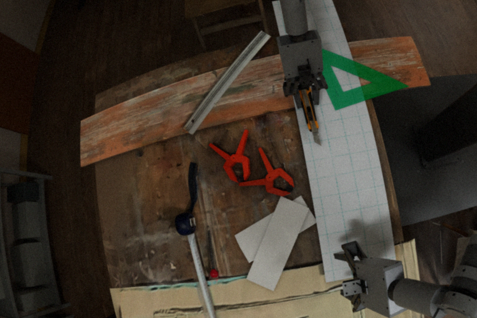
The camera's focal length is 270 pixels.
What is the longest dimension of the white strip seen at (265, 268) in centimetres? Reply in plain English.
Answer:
That's around 25 centimeters.
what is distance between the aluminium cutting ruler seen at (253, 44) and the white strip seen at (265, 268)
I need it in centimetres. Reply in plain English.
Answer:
66 centimeters or so.
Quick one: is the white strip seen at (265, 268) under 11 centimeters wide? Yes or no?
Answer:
yes
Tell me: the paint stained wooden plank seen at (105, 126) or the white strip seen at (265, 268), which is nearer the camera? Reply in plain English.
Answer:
The white strip, it seems.
